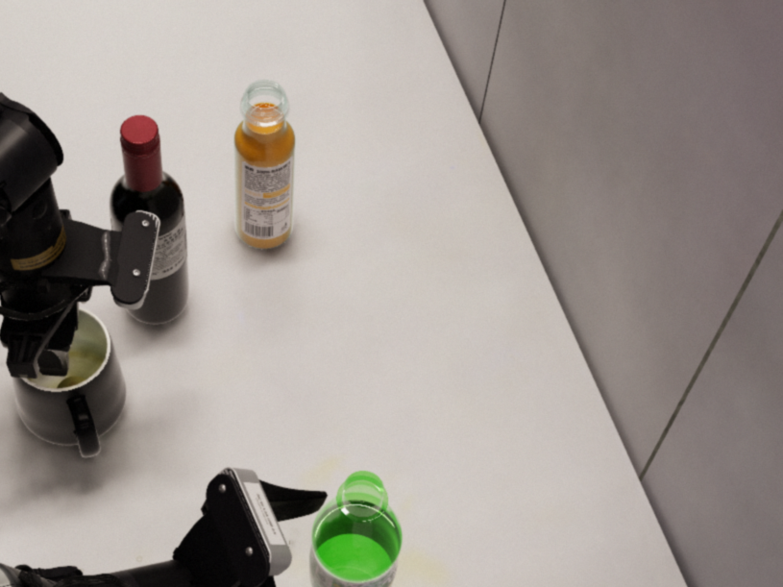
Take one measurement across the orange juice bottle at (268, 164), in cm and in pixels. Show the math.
Actual size ≈ 5.3 cm
Endpoints: (233, 164), (294, 164)
Size in the image = 294 - 233 = 61 px
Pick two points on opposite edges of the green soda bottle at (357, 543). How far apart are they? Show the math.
Actual size ≈ 6.2 cm
Endpoints: (311, 540), (401, 547)
Size in the image = sqrt((401 - 311)^2 + (547 - 540)^2) = 90 px
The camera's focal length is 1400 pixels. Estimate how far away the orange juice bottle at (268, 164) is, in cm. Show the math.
Depth = focal length * actual size / size in the image = 1400 * 5.3 / 61 = 121.6 cm
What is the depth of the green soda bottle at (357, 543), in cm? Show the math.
Depth = focal length * actual size / size in the image = 1400 * 6.2 / 90 = 96.4 cm
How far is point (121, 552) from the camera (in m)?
1.129
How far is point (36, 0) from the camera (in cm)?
145.8
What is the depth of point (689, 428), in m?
1.063
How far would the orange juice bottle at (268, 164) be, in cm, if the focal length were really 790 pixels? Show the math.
Depth = focal length * actual size / size in the image = 790 * 5.3 / 61 = 68.6 cm
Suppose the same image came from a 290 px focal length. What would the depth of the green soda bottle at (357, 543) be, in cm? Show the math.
Depth = focal length * actual size / size in the image = 290 * 6.2 / 90 = 20.0 cm
